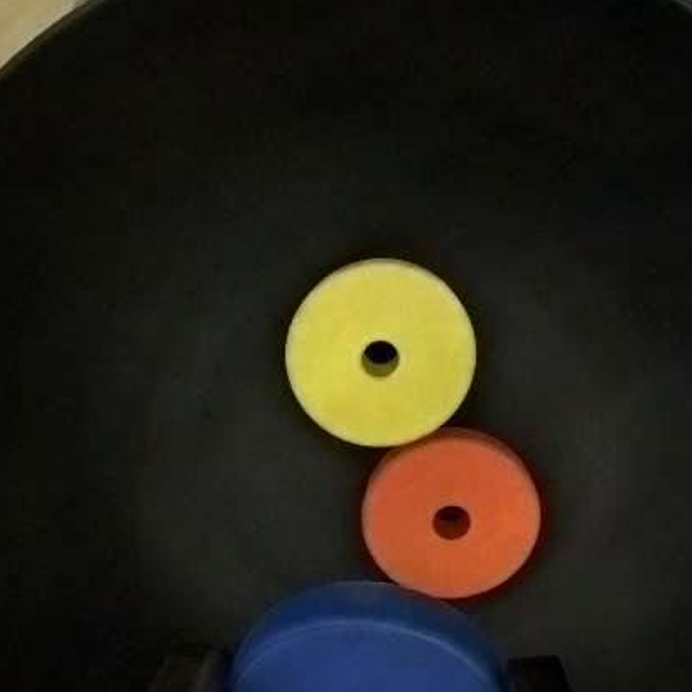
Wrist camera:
distance from camera to the yellow ring at (351,308) (mm):
126
the orange ring at (400,535) camera distance (mm):
134
the surface at (139,171) vs the surface at (275,471) closest:
surface at (139,171)
the surface at (429,275) depth estimate (mm):
124
distance from camera to the surface at (282,660) (mm):
77
